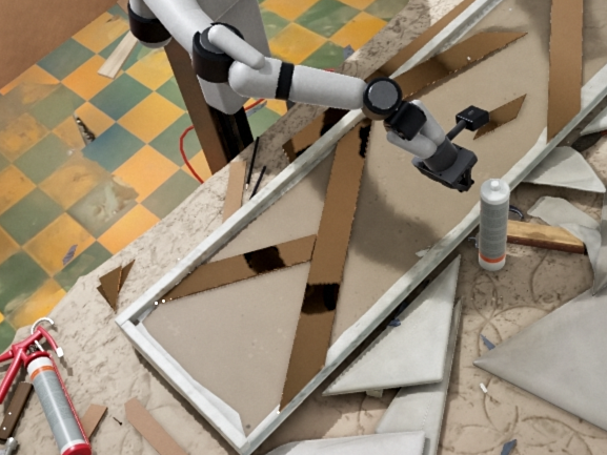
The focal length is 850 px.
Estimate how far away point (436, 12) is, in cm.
205.7
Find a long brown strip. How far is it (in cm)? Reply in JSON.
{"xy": [567, 64], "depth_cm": 175.9}
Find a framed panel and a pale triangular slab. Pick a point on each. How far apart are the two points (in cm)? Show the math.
Framed panel: at (228, 345), depth ~ 152.6 cm
Pale triangular slab: at (392, 367), depth ~ 145.3 cm
Offset in the image plane ~ 28.2 cm
Depth offset = 152.6 - 145.3 = 7.3 cm
Straight-line distance = sqrt(offset in the image plane**2 + depth offset**2) = sqrt(28.2**2 + 7.3**2) = 29.1 cm
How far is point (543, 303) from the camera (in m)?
1.511
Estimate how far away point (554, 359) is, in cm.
141.6
